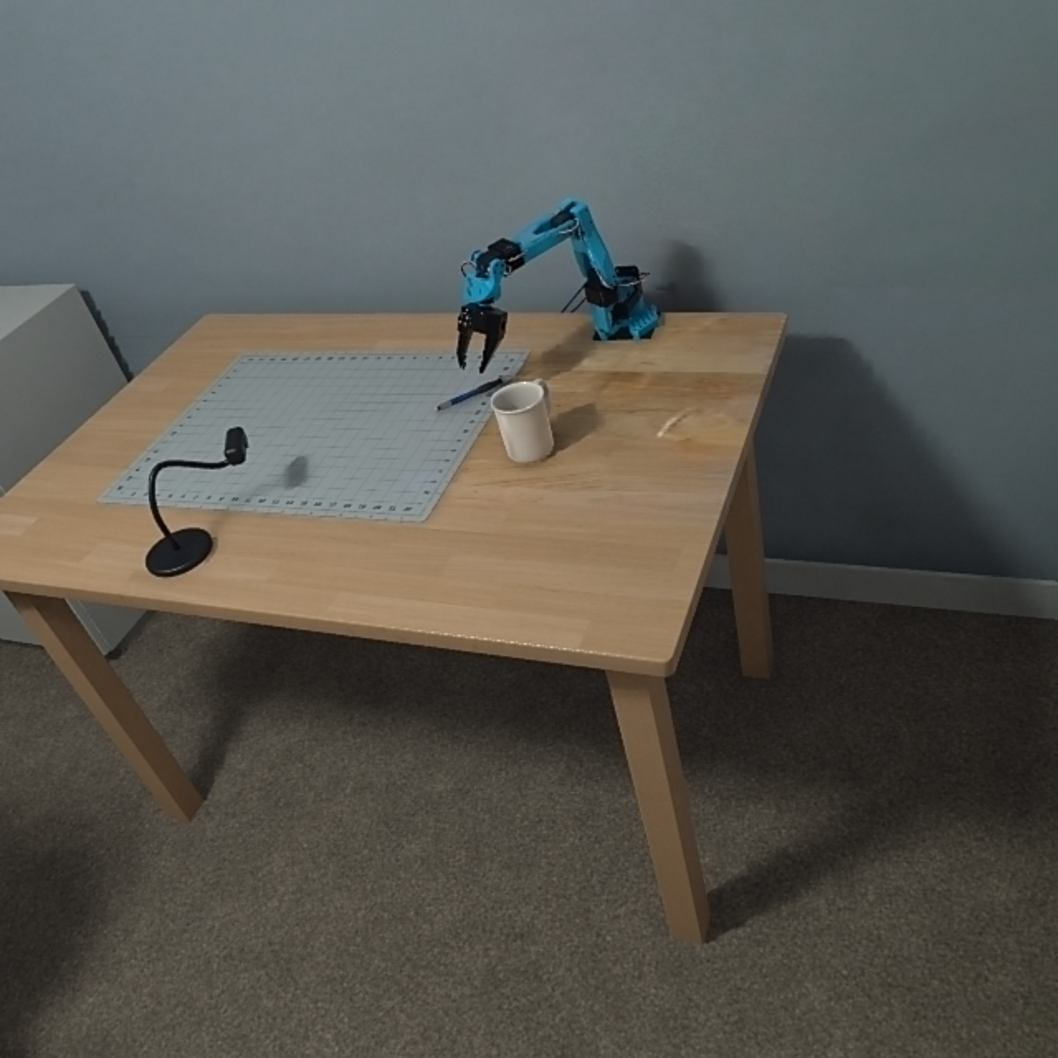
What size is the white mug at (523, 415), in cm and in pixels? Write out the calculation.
Physical size ≈ 11.5 cm
Edge pixels: (516, 383), (535, 460)
Size in pixels = √((535 − 516)² + (460 − 383)²) = 79 px
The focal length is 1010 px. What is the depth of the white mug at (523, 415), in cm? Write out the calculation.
Distance = focal length × physical size ÷ size in pixels = 1010 × 11.5 ÷ 79 = 147.0 cm
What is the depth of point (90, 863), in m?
2.032
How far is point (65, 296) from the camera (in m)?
2.275
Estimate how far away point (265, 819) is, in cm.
202.3
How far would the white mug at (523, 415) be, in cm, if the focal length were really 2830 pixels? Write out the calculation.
Distance = focal length × physical size ÷ size in pixels = 2830 × 11.5 ÷ 79 = 412.0 cm
